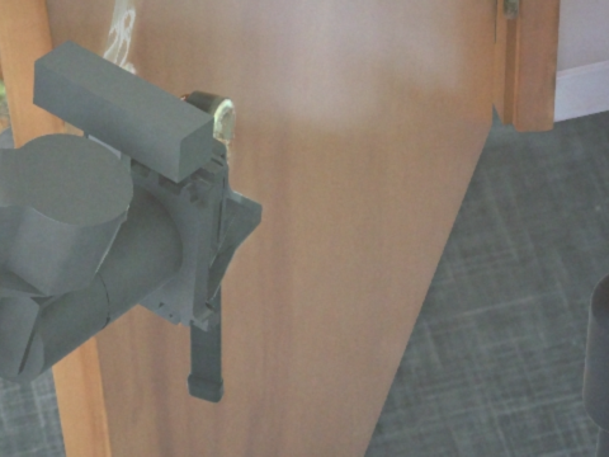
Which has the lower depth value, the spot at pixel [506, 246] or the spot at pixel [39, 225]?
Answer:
the spot at pixel [39, 225]
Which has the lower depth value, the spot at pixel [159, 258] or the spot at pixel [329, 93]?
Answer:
the spot at pixel [159, 258]
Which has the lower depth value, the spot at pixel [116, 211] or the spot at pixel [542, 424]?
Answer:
the spot at pixel [116, 211]
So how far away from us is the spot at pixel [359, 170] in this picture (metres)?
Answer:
roughly 2.23 meters
